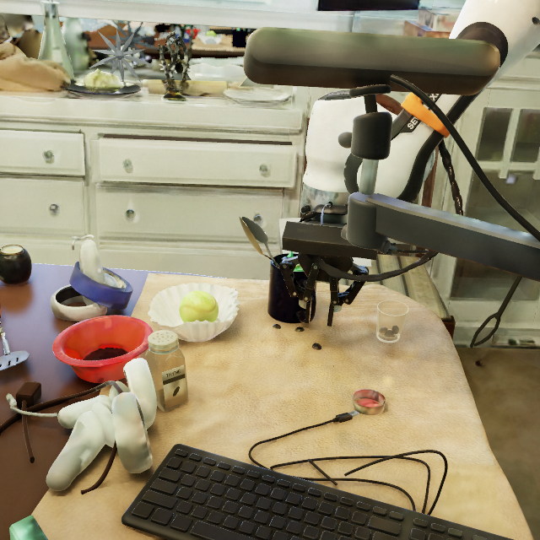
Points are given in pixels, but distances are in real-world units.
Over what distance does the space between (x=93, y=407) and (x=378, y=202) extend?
51.9 cm

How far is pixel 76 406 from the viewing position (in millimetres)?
920

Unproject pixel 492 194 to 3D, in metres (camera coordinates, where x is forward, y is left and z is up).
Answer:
(0.440, -0.134, 0.046)

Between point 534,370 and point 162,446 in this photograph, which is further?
point 534,370

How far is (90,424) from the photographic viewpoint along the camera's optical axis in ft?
2.848

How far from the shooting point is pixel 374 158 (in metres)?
0.504

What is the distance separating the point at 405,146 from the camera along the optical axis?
0.879 m

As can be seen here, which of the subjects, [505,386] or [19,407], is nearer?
[19,407]

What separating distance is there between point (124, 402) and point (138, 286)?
527 mm

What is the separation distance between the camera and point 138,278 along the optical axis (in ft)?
4.483

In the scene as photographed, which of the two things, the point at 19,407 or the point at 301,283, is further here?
the point at 301,283

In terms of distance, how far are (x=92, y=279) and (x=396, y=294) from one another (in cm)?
55.4

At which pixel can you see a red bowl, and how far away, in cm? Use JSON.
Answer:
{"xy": [109, 353], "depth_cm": 109.6}

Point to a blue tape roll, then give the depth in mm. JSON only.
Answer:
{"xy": [108, 300], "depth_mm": 1188}

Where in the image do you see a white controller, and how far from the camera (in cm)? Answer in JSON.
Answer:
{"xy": [78, 445], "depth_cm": 84.7}

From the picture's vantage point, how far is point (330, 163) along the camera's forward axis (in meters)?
0.997

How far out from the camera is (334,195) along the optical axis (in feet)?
3.330

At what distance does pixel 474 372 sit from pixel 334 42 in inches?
91.58

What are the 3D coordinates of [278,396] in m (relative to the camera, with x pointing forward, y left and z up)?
(1.031, -0.013, -0.178)

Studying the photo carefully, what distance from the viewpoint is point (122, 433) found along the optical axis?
0.808 metres
